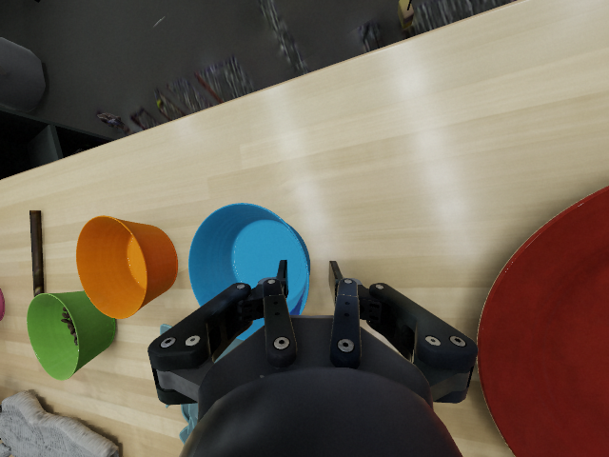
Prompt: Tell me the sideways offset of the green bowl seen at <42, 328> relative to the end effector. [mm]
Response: left by 391 millimeters

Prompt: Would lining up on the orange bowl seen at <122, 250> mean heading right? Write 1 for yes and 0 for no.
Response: 0

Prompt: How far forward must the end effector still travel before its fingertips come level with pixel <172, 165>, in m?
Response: ~0.102 meters

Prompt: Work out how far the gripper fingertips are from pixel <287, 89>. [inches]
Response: ~6.9 inches

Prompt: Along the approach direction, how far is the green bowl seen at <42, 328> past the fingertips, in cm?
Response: ~9.7 centimeters

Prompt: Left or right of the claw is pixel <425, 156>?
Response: right

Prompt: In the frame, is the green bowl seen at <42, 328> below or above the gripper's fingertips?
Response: below

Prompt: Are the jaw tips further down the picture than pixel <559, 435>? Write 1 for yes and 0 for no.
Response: 0

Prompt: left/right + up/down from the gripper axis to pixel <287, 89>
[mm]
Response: left by 20 millimeters; up by 162 millimeters

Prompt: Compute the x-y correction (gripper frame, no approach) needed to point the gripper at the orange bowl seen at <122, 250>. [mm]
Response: left by 251 millimeters; down by 19 millimeters

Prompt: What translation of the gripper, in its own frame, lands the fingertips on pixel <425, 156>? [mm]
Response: right by 97 millimeters; up by 96 millimeters; forward by 15 millimeters

